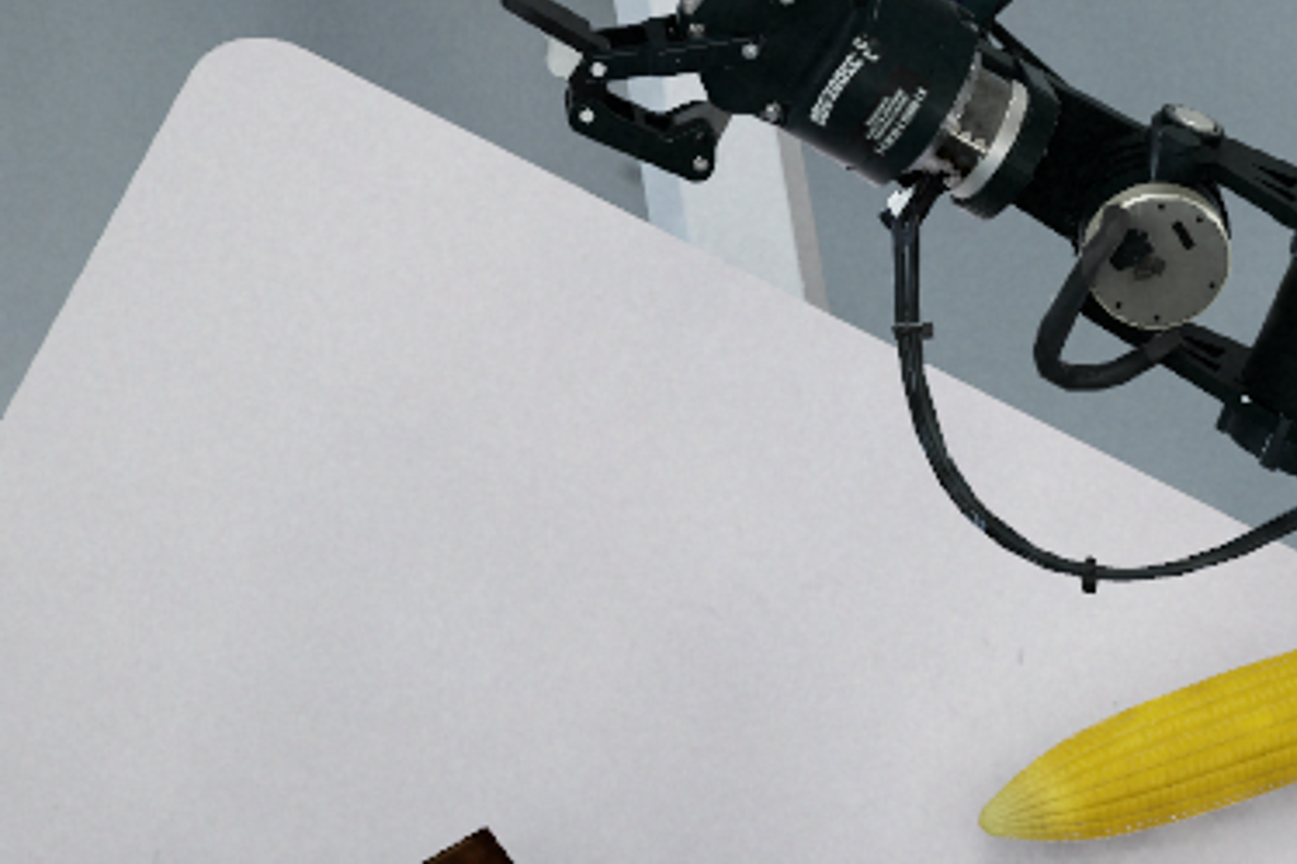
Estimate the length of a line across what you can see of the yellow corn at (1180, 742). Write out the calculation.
Real span ≈ 5.0 cm
Opposite edges: (1163, 694), (1205, 811)
Span in the image = √((1205 − 1163)² + (811 − 694)²) = 124 px
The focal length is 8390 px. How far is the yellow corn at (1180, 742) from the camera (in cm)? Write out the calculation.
Depth = focal length × real span ÷ span in the image = 8390 × 5.0 ÷ 124 = 338.3 cm
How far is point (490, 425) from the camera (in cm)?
342.8
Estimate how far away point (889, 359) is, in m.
3.51
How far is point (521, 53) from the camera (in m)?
4.45
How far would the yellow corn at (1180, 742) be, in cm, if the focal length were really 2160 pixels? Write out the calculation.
Depth = focal length × real span ÷ span in the image = 2160 × 5.0 ÷ 124 = 87.1 cm
